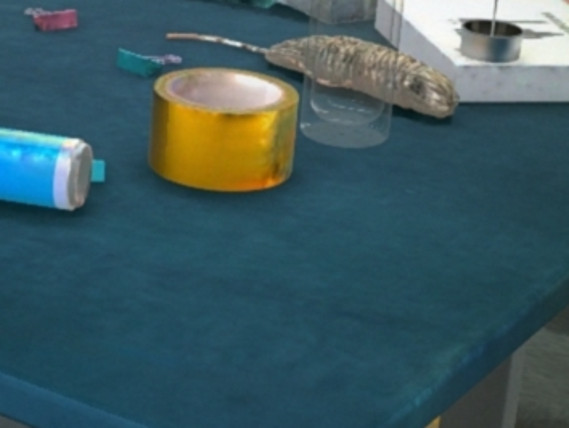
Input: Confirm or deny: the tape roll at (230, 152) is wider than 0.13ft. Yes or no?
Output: yes
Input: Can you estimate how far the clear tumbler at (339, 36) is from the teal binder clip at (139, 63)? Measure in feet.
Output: 0.7ft
